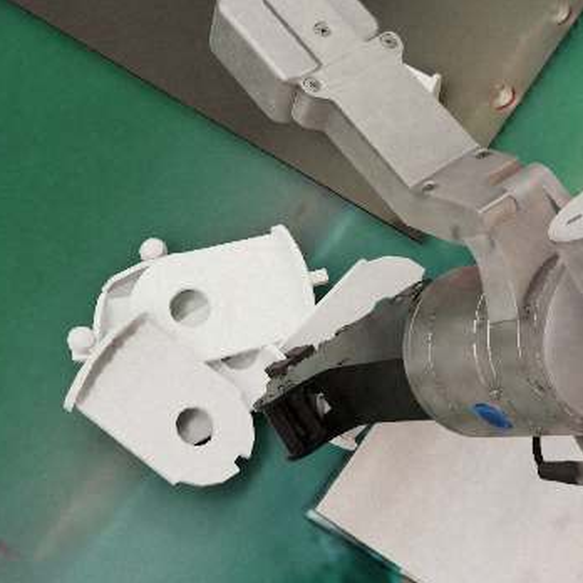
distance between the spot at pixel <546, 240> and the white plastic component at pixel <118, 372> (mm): 291
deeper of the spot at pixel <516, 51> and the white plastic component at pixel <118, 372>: spot at pixel <516, 51>
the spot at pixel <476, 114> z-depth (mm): 748
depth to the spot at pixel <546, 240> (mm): 410
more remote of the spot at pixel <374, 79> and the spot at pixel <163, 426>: spot at pixel <163, 426>
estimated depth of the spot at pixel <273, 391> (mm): 534
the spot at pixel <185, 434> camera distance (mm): 665
